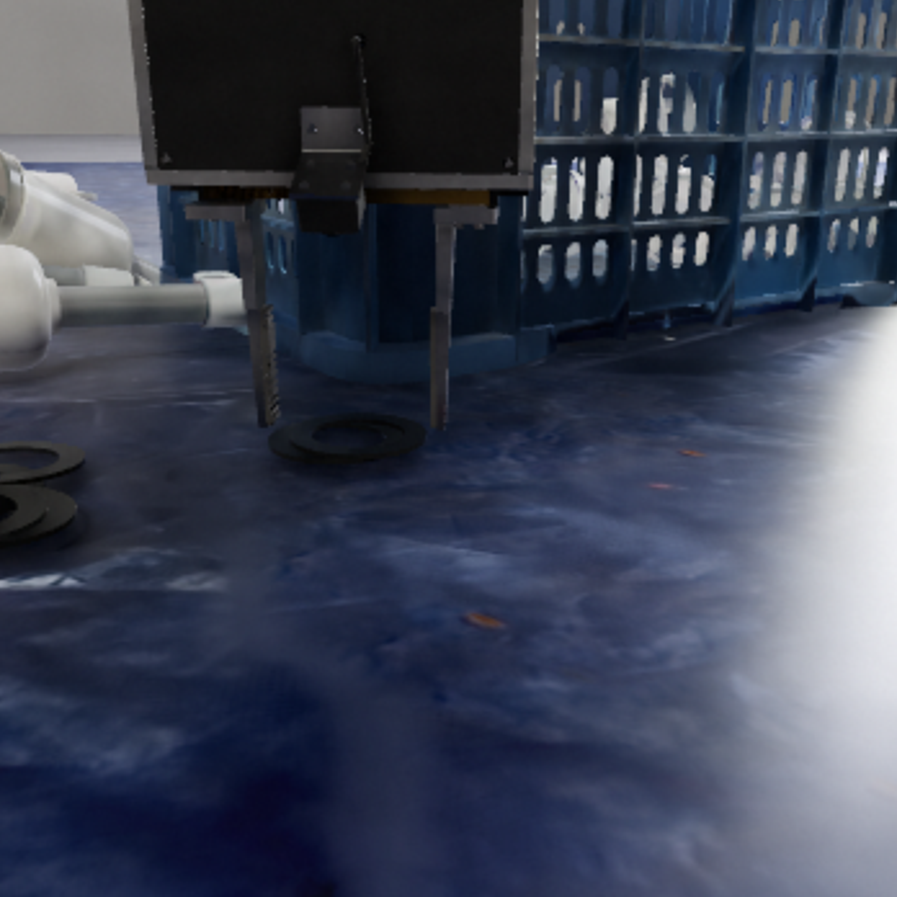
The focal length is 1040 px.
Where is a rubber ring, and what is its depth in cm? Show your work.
Location: (416, 439)
Opposite edges: (288, 435), (427, 435)
Size in pixels = 427 − 288 = 139 px
Real size ≈ 6.4 cm
Distance = focal length × real size / size in pixels = 1040 × 6.4 / 139 = 47.9 cm
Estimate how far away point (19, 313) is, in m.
0.572
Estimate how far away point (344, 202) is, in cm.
40.0
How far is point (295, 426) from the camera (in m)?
0.494
